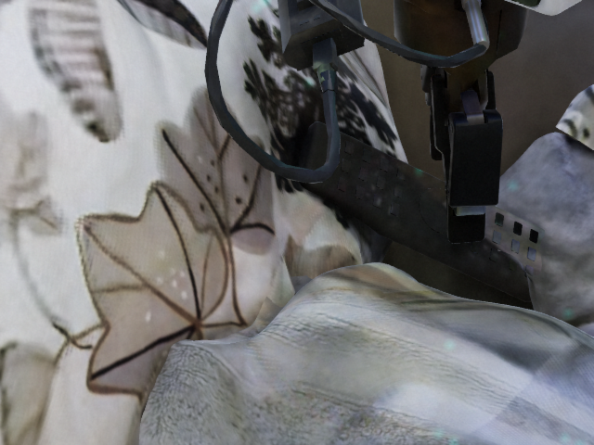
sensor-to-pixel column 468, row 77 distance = 36.6 inches
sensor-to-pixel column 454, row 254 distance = 40.4 inches
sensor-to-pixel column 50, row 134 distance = 33.9 inches
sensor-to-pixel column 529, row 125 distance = 45.0 inches
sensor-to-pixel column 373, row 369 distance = 35.0 inches
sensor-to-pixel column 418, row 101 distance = 45.7 inches
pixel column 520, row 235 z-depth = 41.5 inches
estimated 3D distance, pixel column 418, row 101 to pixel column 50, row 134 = 14.4 inches
